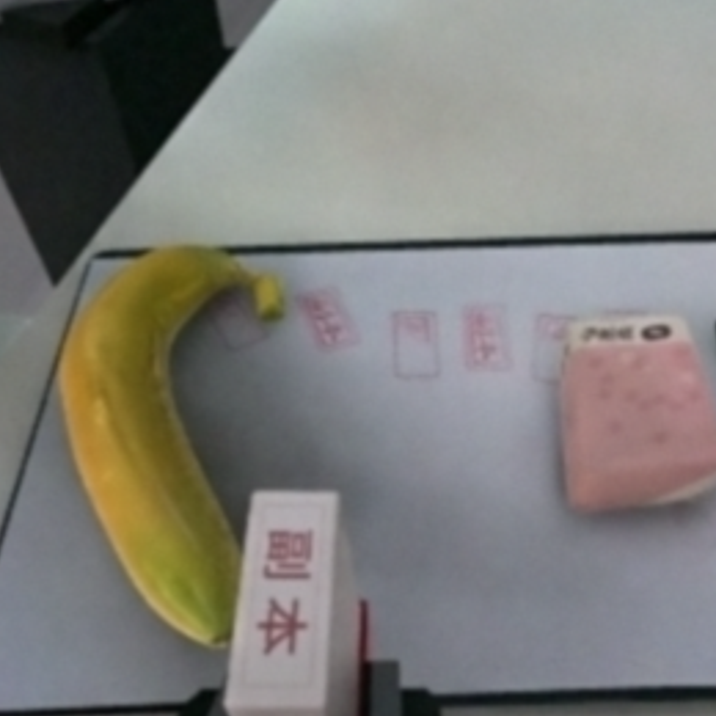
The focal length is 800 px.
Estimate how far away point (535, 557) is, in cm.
27.9
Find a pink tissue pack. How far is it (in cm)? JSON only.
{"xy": [629, 433], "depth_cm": 27.7}
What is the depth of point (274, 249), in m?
0.380
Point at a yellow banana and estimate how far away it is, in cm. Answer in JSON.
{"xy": [169, 502], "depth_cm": 25.5}
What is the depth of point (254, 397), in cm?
32.5
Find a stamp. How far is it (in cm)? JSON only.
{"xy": [301, 582], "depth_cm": 11.1}
